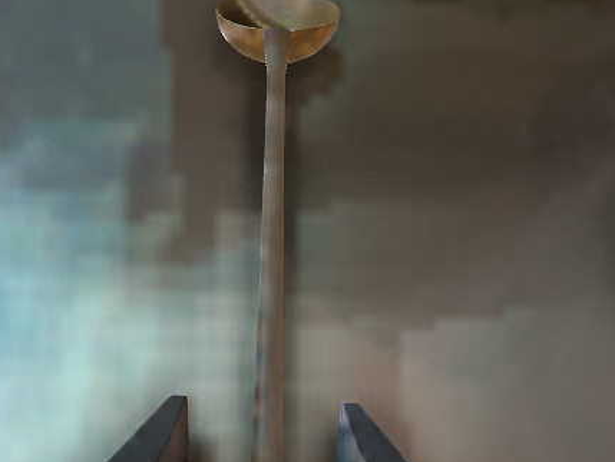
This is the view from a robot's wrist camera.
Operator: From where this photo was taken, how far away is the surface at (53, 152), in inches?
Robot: 6.0
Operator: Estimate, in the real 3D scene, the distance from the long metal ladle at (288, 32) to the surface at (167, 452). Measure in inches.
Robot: 4.4
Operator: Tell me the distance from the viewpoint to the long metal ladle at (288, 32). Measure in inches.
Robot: 6.2
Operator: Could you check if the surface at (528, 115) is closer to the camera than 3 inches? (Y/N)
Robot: N
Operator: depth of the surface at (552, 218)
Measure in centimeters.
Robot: 15.0
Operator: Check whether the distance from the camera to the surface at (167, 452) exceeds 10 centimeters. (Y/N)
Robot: N
